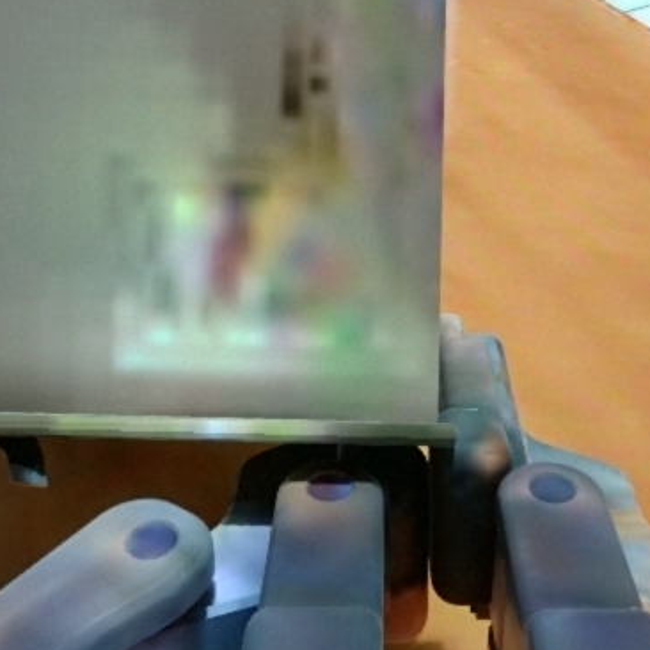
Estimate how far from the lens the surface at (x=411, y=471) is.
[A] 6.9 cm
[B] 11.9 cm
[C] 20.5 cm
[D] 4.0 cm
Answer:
B
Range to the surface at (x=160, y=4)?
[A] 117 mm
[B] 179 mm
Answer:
A
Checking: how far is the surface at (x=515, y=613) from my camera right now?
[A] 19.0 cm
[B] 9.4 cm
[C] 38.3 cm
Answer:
B
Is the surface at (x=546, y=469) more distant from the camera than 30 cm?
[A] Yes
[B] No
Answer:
B
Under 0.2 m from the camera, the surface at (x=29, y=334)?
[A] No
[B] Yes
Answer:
B
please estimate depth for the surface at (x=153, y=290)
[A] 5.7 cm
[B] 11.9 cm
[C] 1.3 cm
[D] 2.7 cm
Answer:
B
